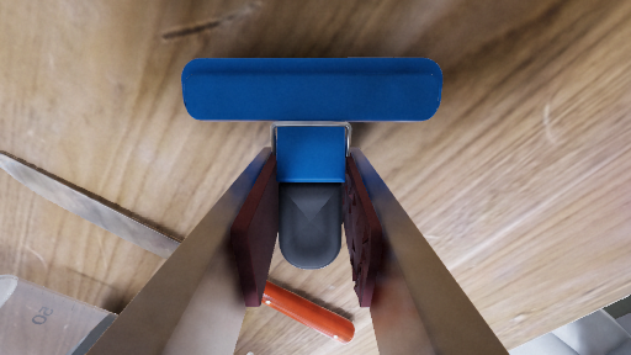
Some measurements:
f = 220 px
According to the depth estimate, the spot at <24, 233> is 5 inches from the camera.
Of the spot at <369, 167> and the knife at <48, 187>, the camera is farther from the knife at <48, 187>.
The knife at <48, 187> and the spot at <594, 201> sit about 10 inches from each other.
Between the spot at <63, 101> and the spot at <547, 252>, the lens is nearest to the spot at <63, 101>.
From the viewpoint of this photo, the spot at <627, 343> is 11 inches away.
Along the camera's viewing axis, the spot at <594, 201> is 4 inches out.
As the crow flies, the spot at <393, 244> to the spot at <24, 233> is 8 inches.
